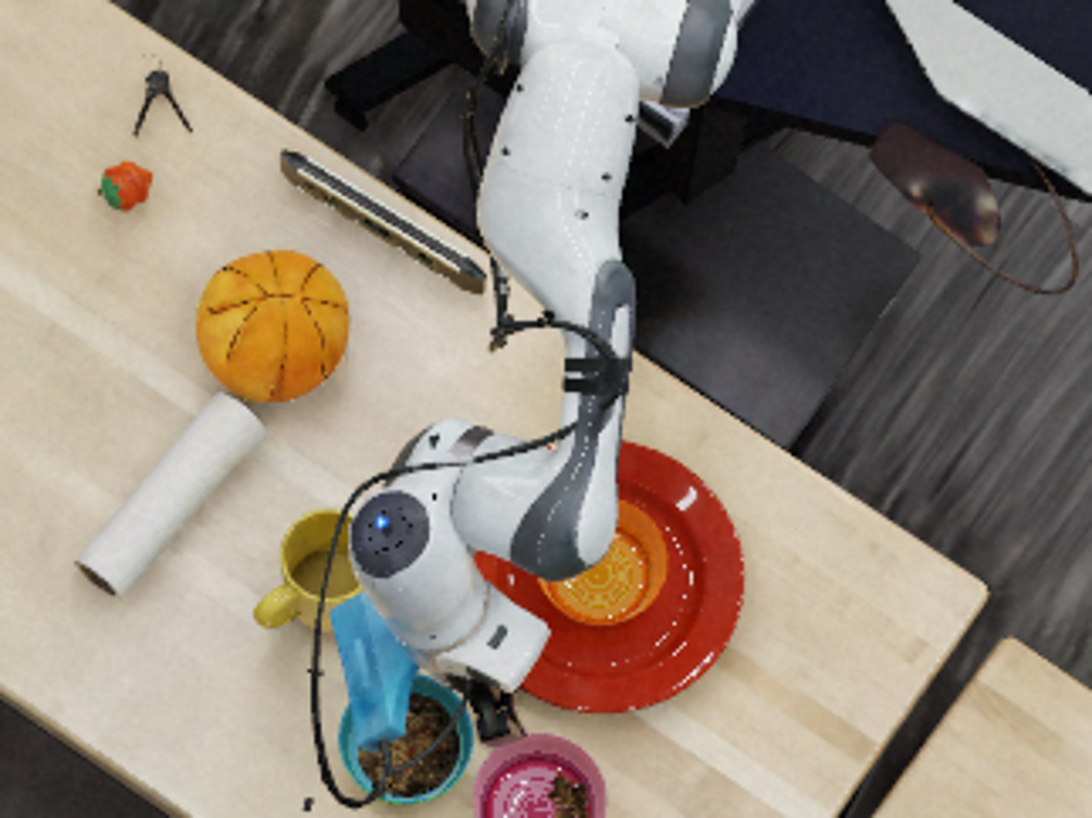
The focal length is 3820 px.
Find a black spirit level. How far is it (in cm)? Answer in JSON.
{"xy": [390, 224], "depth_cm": 349.6}
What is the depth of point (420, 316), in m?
3.519
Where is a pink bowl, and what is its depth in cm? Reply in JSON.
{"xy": [525, 768], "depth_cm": 340.4}
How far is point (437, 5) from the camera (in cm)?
416.0
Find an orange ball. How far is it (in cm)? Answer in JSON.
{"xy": [245, 316], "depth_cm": 339.4}
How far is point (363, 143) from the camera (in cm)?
460.6
